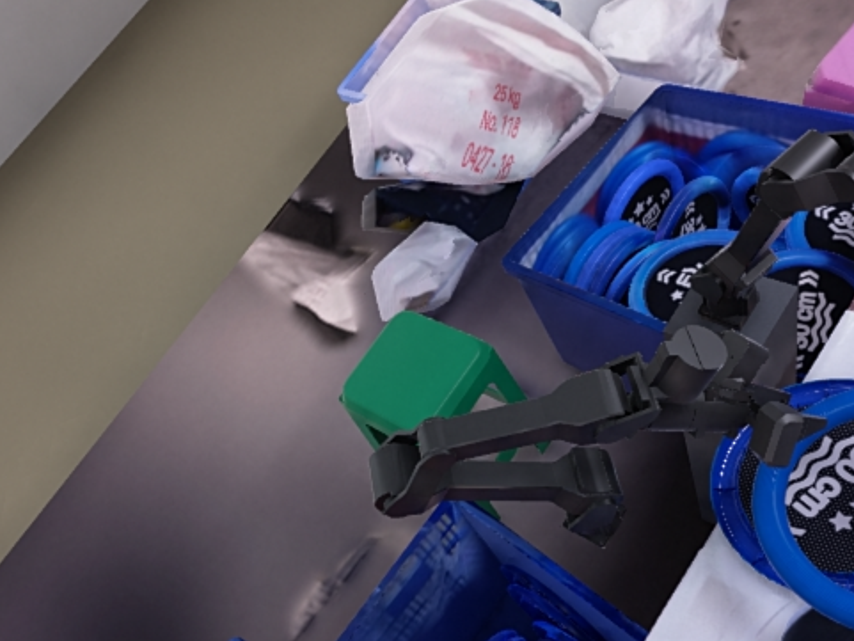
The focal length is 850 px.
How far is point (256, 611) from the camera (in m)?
2.198
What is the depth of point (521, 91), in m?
2.062
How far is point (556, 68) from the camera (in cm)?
202.9
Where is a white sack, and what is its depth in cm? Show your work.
Pixel: (505, 75)
Endpoints: (419, 179), (550, 12)
Apparent size = sqrt((550 - 419)**2 + (179 - 12)**2) = 212 px
Real size ~ 50.8 cm
Depth = focal length * real size / apparent size = 850 * 50.8 / 212 = 203.7 cm
